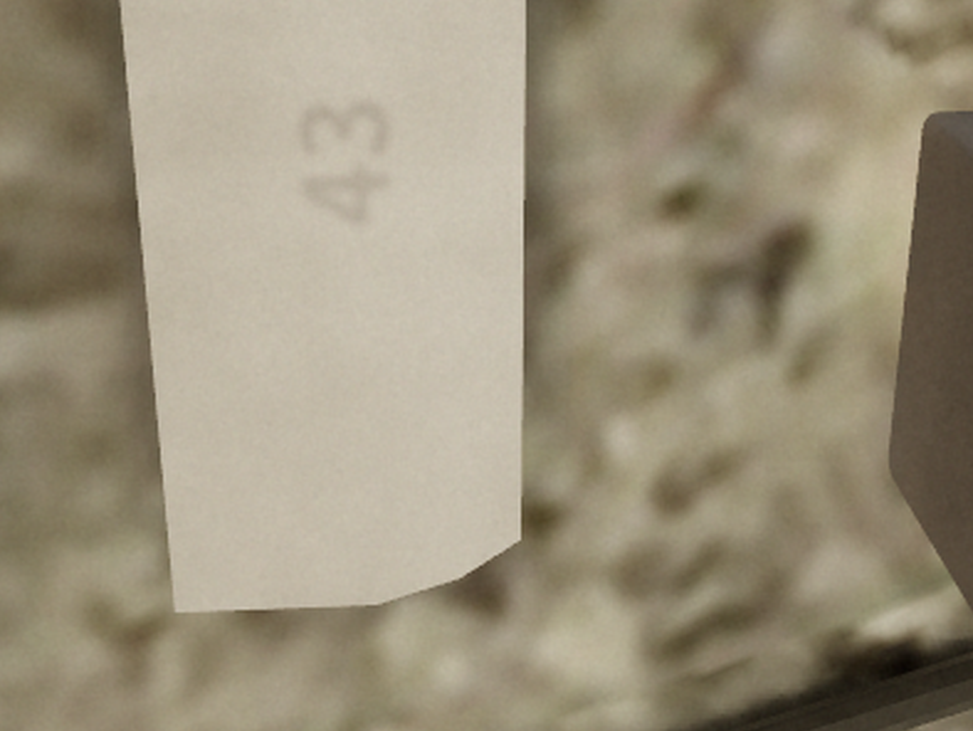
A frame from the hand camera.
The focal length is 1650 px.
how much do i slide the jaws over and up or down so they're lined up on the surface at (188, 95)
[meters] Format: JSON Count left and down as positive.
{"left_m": 0.011, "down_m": -0.001}

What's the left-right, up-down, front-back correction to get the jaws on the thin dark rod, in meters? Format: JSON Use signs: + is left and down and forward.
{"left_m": -0.043, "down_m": 0.058, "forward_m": 0.046}

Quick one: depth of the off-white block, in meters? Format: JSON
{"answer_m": 0.102}

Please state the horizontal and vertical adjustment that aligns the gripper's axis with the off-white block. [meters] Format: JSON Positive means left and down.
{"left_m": 0.001, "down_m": -0.003}

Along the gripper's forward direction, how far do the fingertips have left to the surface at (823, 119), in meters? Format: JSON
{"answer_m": 0.049}

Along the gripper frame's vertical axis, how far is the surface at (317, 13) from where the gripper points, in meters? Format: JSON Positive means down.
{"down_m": -0.006}

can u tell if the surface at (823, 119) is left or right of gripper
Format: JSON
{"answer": "right"}

